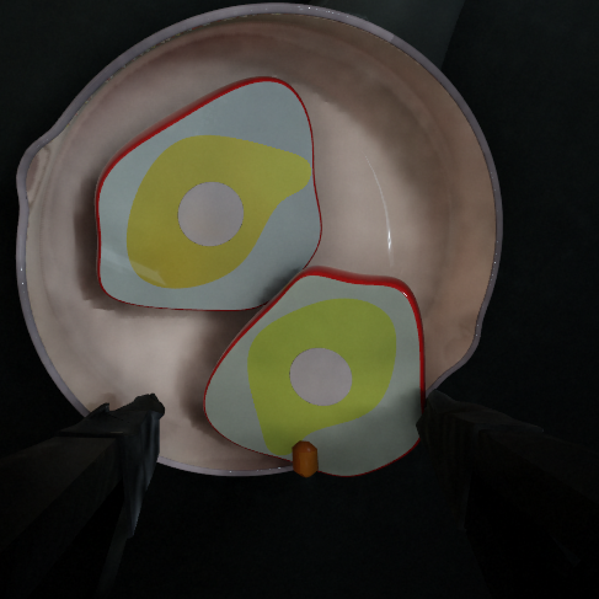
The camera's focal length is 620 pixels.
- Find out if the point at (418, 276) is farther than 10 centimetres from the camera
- Yes.
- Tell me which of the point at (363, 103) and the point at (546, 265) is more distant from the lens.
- The point at (546, 265).
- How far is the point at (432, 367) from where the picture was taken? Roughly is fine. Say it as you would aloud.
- Eighteen centimetres.
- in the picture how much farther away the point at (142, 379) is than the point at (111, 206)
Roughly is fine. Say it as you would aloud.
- Three centimetres.
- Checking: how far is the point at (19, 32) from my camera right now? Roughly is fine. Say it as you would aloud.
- Fourteen centimetres.
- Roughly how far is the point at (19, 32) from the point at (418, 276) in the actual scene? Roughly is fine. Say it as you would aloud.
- Twelve centimetres.
